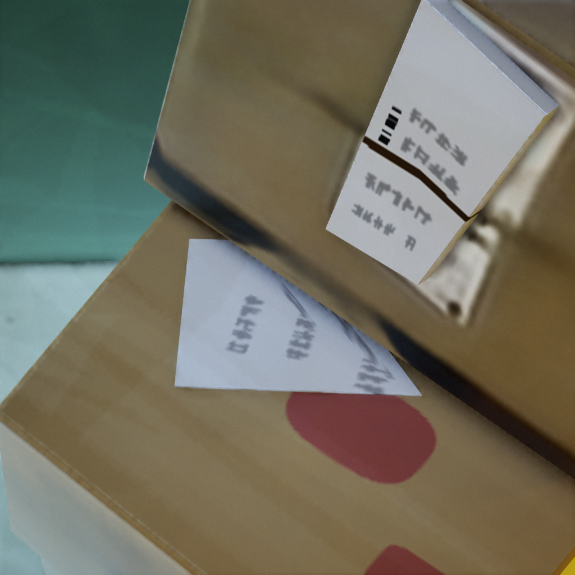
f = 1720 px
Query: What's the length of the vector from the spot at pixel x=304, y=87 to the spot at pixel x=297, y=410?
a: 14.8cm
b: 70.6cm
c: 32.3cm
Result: a: 14.8cm
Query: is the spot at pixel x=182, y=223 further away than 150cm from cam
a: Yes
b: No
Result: b: No
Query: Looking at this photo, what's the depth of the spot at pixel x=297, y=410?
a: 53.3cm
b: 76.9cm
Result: b: 76.9cm
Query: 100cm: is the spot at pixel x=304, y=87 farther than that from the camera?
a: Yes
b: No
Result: b: No
